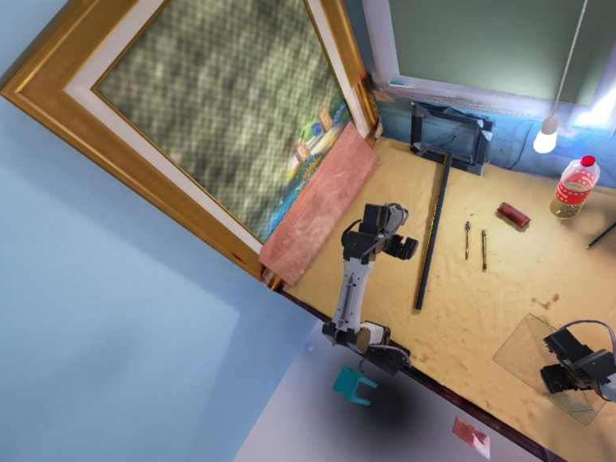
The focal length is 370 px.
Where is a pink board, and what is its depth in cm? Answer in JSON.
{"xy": [297, 233], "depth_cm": 146.7}
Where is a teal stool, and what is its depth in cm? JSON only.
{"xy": [349, 382], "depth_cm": 166.4}
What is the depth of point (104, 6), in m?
0.724
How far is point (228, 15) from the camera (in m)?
0.936
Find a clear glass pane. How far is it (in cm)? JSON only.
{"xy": [520, 361], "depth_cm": 109.1}
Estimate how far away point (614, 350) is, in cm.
76.5
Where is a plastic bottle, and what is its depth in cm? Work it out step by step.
Pixel: (565, 196)
Edges: (560, 179), (588, 195)
Size in the image = √((588 - 560)² + (195 - 179)²) = 32 px
Physical size ≈ 9.1 cm
Depth = focal length · physical size / size in the image = 370 · 9.1 / 32 = 105.2 cm
